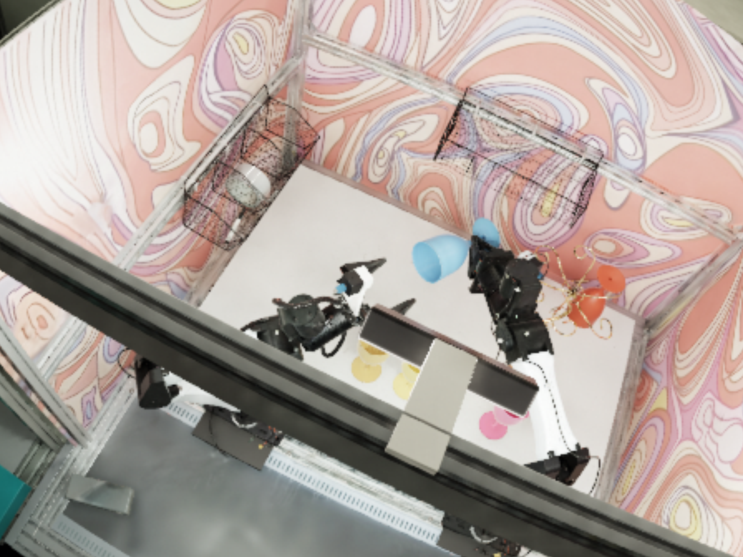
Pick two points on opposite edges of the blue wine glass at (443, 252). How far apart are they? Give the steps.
Real span ~ 11.2 cm
Opposite edges: (415, 268), (467, 240)
Apparent span = sqrt((467 - 415)**2 + (268 - 240)**2) = 59 px
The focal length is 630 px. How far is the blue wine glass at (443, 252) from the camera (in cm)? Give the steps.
Distance = focal length * real span / apparent span = 630 * 11.2 / 59 = 119.6 cm
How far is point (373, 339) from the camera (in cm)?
54.1
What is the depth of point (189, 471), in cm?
133.4
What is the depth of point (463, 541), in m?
1.34
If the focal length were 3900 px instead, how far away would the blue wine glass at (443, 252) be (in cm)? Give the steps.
Distance = focal length * real span / apparent span = 3900 * 11.2 / 59 = 740.3 cm
